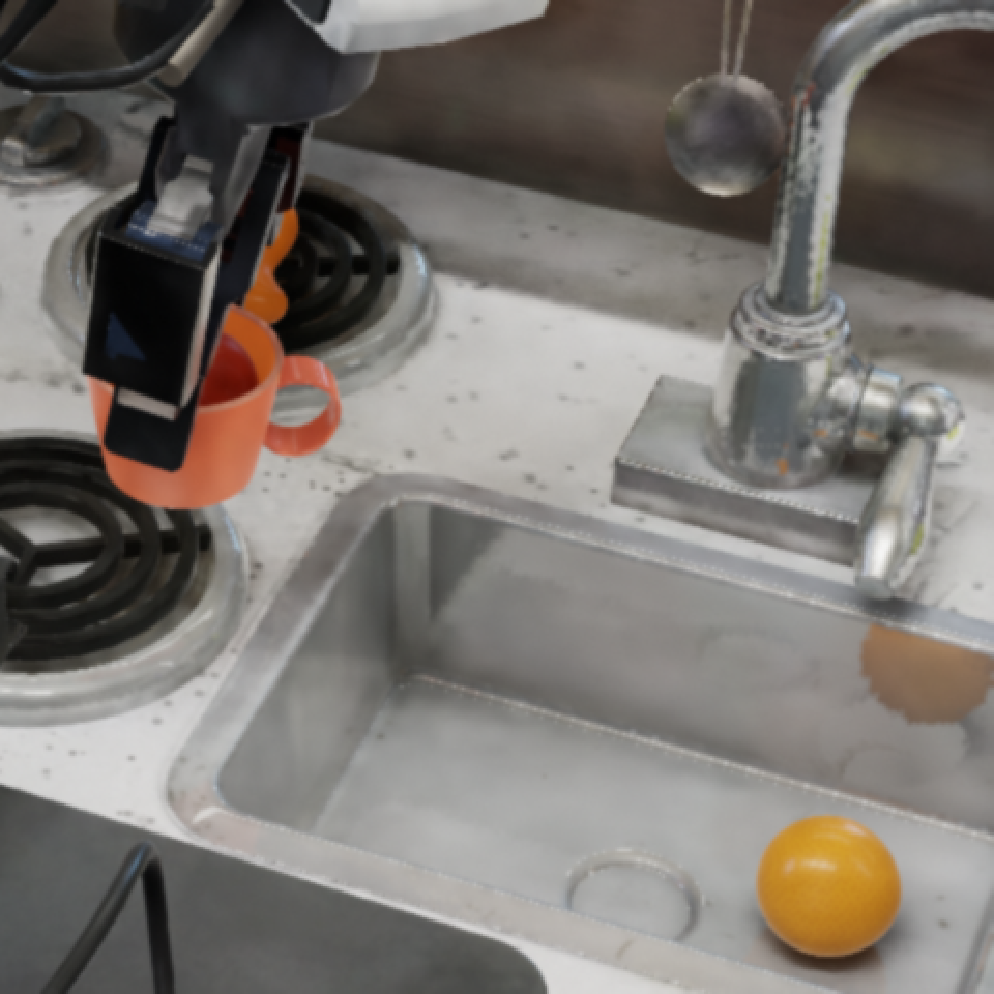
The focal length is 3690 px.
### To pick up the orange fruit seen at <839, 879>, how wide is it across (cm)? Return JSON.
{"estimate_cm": 4.3}

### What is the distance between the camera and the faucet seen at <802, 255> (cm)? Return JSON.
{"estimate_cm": 112.7}

